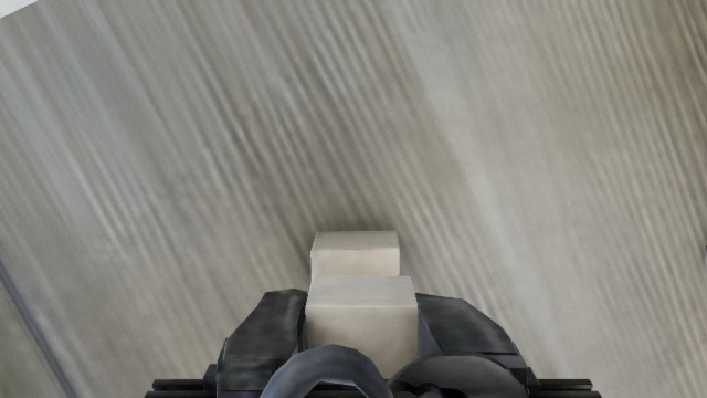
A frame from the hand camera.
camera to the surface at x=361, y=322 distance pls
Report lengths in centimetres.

17.7

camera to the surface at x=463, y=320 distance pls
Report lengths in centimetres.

16.9

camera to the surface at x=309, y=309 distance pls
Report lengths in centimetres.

17.6

